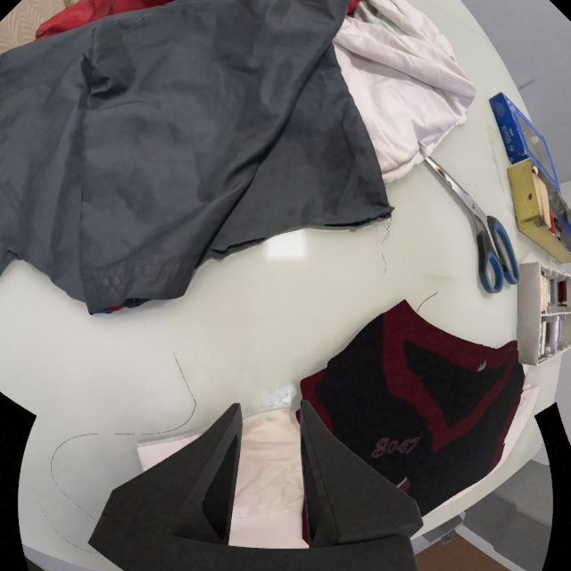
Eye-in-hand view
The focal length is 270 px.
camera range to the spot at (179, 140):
15.7 cm
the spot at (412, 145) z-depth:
20.8 cm
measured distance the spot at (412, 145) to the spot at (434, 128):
3.6 cm
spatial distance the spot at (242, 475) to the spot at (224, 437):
12.1 cm
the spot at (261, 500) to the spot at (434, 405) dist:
17.1 cm
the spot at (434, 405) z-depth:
20.3 cm
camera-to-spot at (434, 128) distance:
20.2 cm
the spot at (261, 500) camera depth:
16.6 cm
